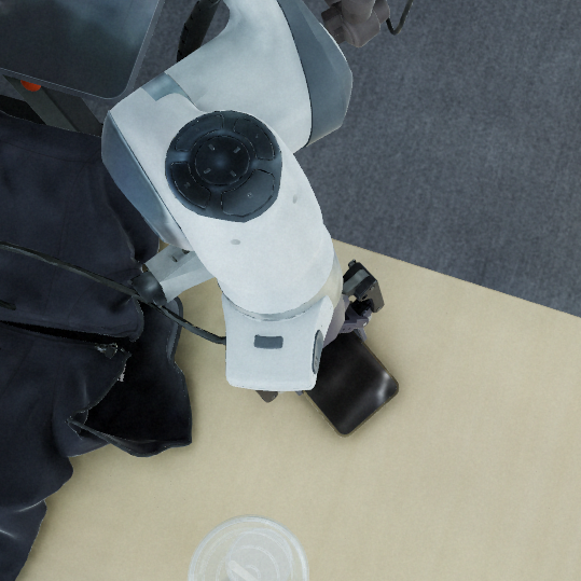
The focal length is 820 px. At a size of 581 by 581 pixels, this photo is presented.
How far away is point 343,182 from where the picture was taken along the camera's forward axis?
5.182 feet

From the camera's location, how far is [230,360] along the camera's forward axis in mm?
597

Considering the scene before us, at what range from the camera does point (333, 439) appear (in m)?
0.792

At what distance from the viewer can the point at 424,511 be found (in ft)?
2.536

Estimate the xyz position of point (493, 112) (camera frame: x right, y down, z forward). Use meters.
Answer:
(0.404, -0.355, 1.598)

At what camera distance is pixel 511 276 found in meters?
1.526

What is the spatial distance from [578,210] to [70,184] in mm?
1056

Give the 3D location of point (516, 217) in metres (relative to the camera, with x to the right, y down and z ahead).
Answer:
(0.440, -0.143, 1.550)

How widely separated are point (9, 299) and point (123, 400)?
0.143m

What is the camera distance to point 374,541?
76.9 cm

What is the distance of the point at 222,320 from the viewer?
0.822 metres

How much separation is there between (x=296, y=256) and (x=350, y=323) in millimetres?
211

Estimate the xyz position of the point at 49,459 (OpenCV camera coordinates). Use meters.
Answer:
(-0.211, 0.150, 0.749)

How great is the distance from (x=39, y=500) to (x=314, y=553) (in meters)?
0.250

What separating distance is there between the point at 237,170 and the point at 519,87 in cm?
127.2

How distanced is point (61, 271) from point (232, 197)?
1.238ft

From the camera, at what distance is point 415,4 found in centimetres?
165.4

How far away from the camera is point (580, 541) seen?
75.9cm
